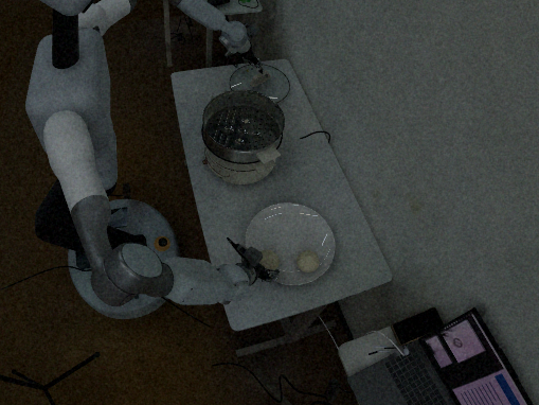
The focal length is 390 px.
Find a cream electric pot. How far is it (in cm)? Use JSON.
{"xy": [232, 175], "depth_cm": 139.5}
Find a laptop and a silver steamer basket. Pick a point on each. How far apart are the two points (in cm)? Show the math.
Laptop: pixel (451, 404), depth ~ 93.5 cm
Silver steamer basket: pixel (255, 101), depth ~ 149.1 cm
Offset in the image plane ~ 112.5 cm
Depth offset = 149.1 - 93.5 = 55.6 cm
Distance = sqrt(offset in the image plane**2 + depth offset**2) = sqrt(112.5**2 + 55.6**2) = 125.5 cm
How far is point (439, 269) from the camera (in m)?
1.097
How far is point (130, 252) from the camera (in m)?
0.620
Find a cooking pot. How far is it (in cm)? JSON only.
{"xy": [246, 165], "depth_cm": 135.5}
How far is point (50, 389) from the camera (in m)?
1.303
